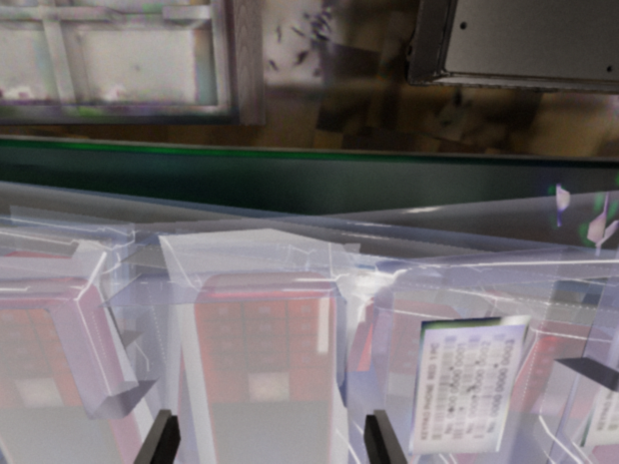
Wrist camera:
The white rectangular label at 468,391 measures 4.1 cm across.
